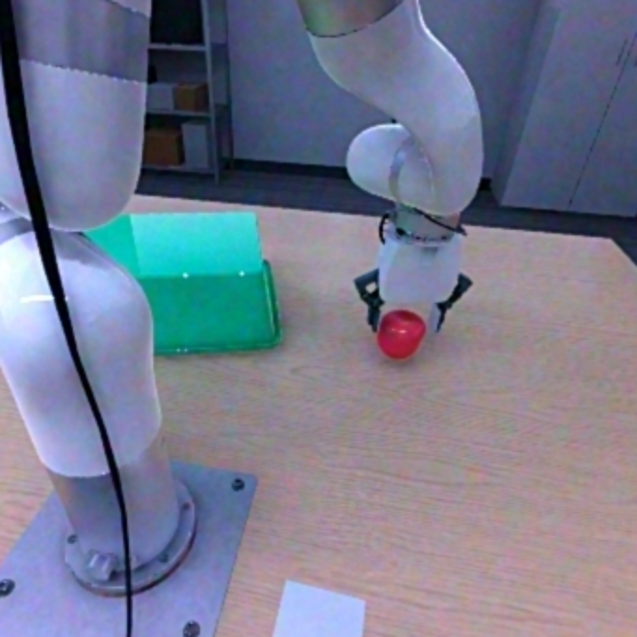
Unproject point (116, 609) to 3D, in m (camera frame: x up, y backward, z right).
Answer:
(-0.262, -0.392, -0.182)

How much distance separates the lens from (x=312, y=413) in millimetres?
610

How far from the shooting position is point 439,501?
1.688 feet

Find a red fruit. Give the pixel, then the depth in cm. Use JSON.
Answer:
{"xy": [396, 337], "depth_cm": 67.0}

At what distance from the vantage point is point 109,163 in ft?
0.77

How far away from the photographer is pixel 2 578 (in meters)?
0.40

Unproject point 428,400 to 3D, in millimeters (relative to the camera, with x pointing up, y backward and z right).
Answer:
(-118, -646, 154)

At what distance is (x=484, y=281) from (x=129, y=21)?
2.787 ft

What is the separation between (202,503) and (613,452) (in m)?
0.51

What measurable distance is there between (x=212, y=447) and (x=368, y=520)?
0.673 ft

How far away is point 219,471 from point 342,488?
0.14 metres

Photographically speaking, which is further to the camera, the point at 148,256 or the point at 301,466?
the point at 148,256

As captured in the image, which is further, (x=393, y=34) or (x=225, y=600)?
(x=225, y=600)

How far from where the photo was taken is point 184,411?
59.5 cm

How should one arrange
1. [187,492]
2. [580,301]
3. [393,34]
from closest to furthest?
[393,34] < [187,492] < [580,301]

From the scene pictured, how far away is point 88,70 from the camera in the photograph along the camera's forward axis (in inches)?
8.22

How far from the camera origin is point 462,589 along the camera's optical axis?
0.44 meters

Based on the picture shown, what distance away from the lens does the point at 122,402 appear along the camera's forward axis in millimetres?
305
